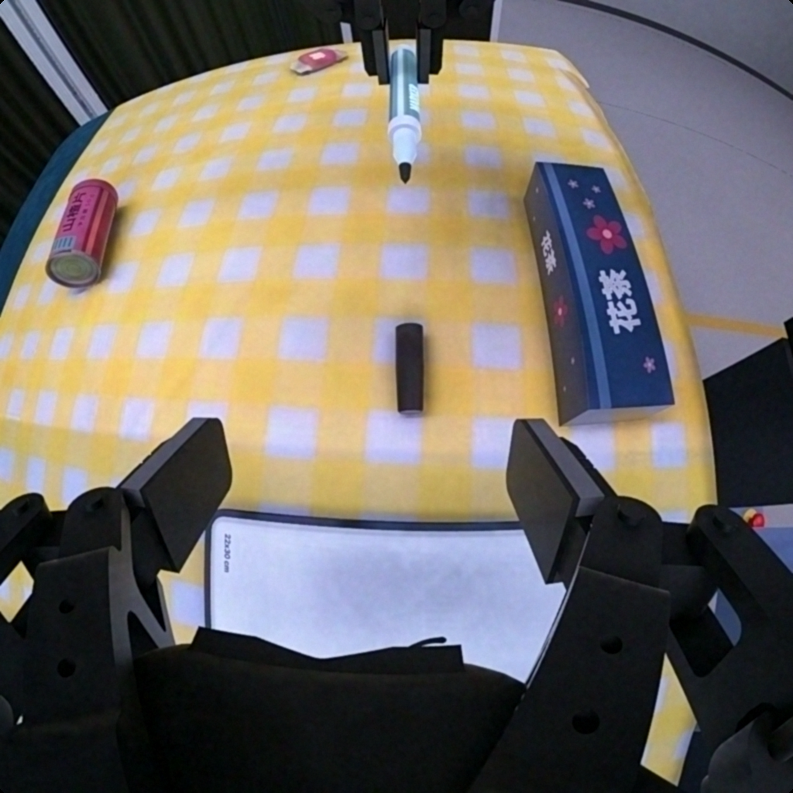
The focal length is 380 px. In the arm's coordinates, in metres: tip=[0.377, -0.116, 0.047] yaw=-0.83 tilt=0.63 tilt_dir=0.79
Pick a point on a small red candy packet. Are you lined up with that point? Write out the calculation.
Small red candy packet: pixel (311, 62)
Where the gripper would land if it went straight down: (388, 472)
Gap right in the image: about -0.084 m
Gap up in the image: about 0.407 m
Image right, in the arm's axes = (cos(yaw), sin(yaw)) = (cos(-0.83), sin(-0.83)) = (0.675, -0.738)
Image up, in the arm's axes = (-sin(yaw), cos(yaw)) = (0.738, 0.675)
Move = gap right * image right + gap up * image up = -0.084 * (0.675, -0.738) + 0.407 * (0.738, 0.675) = (0.244, 0.337) m
Target = tip + move = (0.377, -0.116) + (0.244, 0.337) = (0.621, 0.221) m
Distance to move = sqrt(0.244^2 + 0.337^2) = 0.416 m
Lined up (within 0.02 m)? 0.416 >= 0.02, so no
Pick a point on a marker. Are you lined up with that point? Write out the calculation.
Marker: pixel (400, 130)
Where the gripper would land if it went straight down: (388, 472)
Gap right in the image: about 0.010 m
Gap up in the image: about 0.138 m
Image right, in the arm's axes = (cos(yaw), sin(yaw)) = (cos(-0.83), sin(-0.83)) = (0.675, -0.738)
Image up, in the arm's axes = (-sin(yaw), cos(yaw)) = (0.738, 0.675)
Move = gap right * image right + gap up * image up = 0.010 * (0.675, -0.738) + 0.138 * (0.738, 0.675) = (0.109, 0.086) m
Target = tip + move = (0.377, -0.116) + (0.109, 0.086) = (0.486, -0.030) m
Distance to move = sqrt(0.109^2 + 0.086^2) = 0.139 m
Lined up (within 0.02 m)? 0.139 >= 0.02, so no
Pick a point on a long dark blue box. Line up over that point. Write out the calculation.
Long dark blue box: pixel (599, 300)
Where the gripper would land if it went straight down: (388, 472)
Gap right in the image: about 0.110 m
Gap up in the image: about 0.079 m
Image right, in the arm's axes = (cos(yaw), sin(yaw)) = (cos(-0.83), sin(-0.83)) = (0.675, -0.738)
Image up, in the arm's axes = (-sin(yaw), cos(yaw)) = (0.738, 0.675)
Move = gap right * image right + gap up * image up = 0.110 * (0.675, -0.738) + 0.079 * (0.738, 0.675) = (0.133, -0.028) m
Target = tip + move = (0.377, -0.116) + (0.133, -0.028) = (0.510, -0.144) m
Distance to move = sqrt(0.133^2 + (-0.028)^2) = 0.136 m
Lined up to begin with (within 0.02 m)? 0.136 >= 0.02, so no
